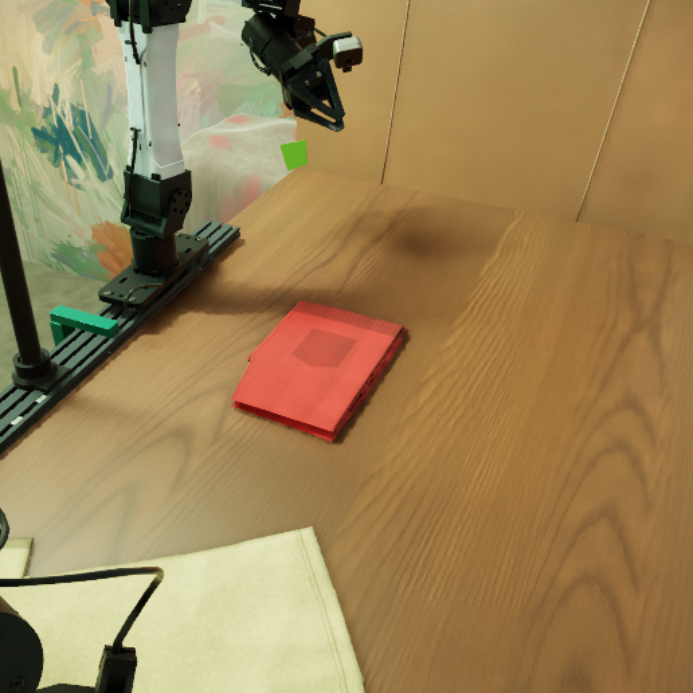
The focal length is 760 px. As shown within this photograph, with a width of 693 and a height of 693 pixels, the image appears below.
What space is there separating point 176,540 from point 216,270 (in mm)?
532

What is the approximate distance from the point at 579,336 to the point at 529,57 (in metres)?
0.50

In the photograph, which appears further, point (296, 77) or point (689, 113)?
point (689, 113)

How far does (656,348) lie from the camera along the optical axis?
1.04 m

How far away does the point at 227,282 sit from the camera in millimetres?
1151

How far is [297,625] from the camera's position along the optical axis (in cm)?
67.1

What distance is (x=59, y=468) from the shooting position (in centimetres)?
82.4

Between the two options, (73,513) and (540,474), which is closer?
(73,513)

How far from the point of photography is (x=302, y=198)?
1408 mm

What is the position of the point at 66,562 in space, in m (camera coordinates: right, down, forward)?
(-0.267, 0.205, 0.724)

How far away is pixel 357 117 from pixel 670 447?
0.84 metres

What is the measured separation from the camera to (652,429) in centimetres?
90.4

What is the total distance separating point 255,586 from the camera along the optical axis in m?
0.70

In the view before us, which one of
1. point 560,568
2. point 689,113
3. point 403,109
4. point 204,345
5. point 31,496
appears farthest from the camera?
point 403,109

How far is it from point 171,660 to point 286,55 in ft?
2.67

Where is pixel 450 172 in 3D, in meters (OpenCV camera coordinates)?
(0.194, -0.324, 1.402)

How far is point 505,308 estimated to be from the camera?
1114 millimetres
